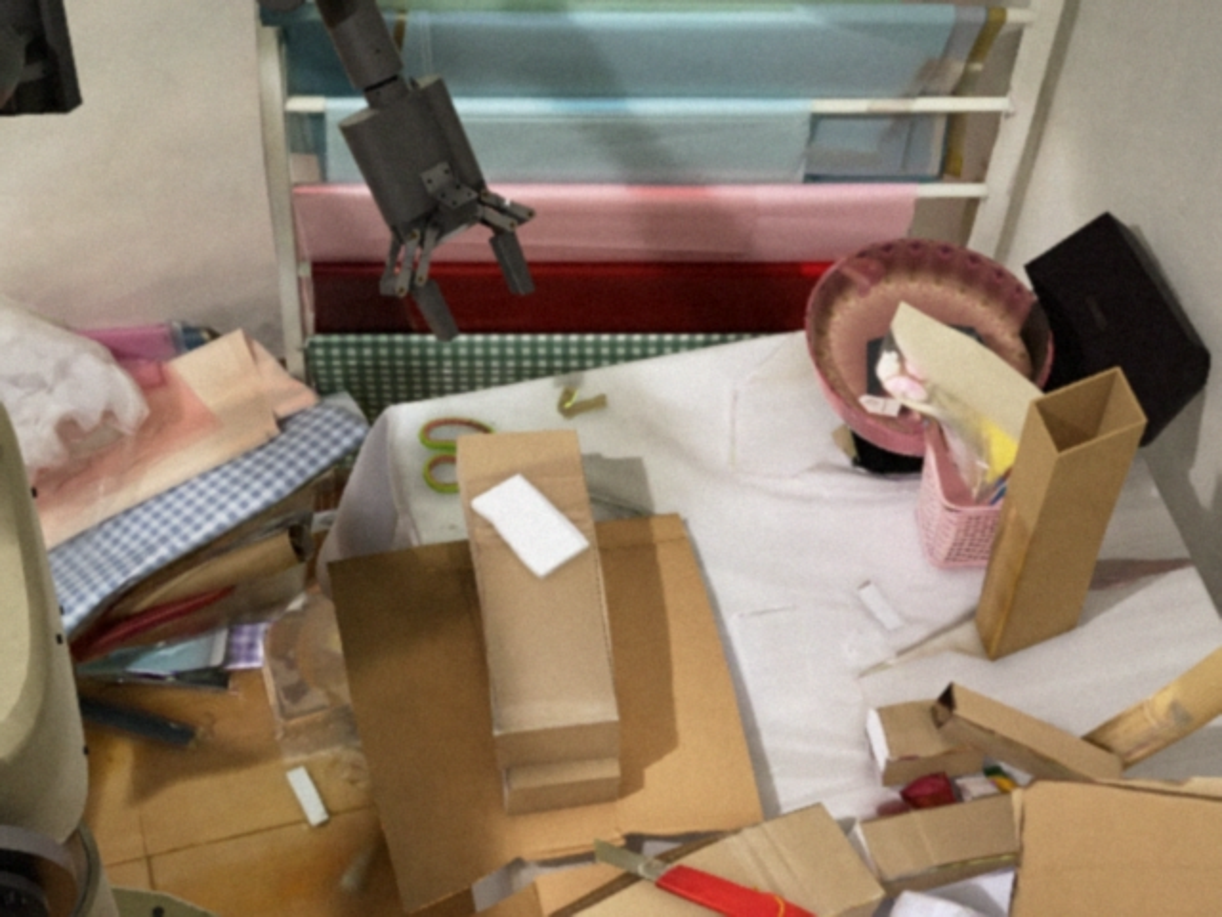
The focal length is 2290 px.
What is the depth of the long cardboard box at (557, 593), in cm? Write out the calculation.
Real span ≈ 10.5 cm
Opposite edges: (481, 604), (604, 587)
Apparent span = sqrt((604 - 481)^2 + (604 - 587)^2) = 124 px
Distance from the camera = focal length * real span / apparent span = 2290 * 10.5 / 124 = 193.9 cm
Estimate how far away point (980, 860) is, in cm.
190.1
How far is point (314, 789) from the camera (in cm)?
278.3
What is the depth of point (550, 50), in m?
2.368
